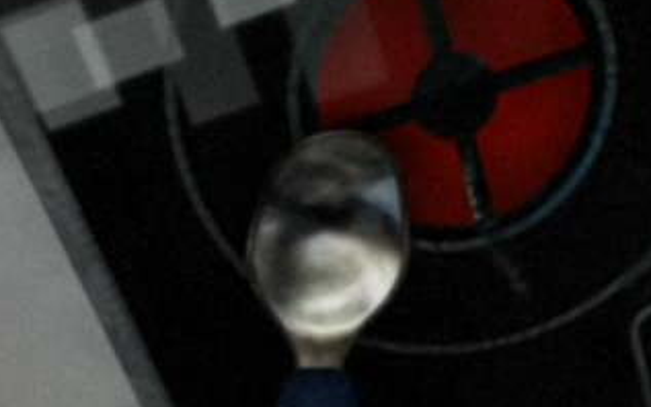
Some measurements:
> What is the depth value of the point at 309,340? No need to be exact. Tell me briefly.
6 inches from the camera.
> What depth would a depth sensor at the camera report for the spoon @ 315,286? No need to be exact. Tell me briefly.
The depth is 6 inches.
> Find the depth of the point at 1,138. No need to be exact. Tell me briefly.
Roughly 5 inches.
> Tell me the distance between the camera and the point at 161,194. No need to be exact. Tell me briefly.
Close to 5 inches.
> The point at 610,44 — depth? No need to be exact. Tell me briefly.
5 inches or so.
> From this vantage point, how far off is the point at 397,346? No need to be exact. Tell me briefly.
I'd estimate 6 inches.
